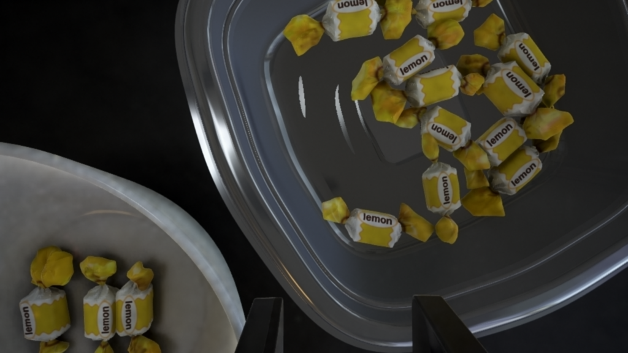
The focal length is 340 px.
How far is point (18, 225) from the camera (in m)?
0.154
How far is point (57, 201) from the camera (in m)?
0.154
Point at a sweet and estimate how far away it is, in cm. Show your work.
Location: (434, 180)
Edge pixels: (432, 136), (450, 243)
Apparent size = sqrt((450 - 432)**2 + (243 - 136)**2) = 109 px
Real size ~ 5.1 cm
Distance from the camera = focal length * real size / apparent size = 340 * 5.1 / 109 = 15.9 cm
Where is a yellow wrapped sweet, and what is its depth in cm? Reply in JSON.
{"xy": [95, 298], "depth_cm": 15.4}
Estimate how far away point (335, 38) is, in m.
0.158
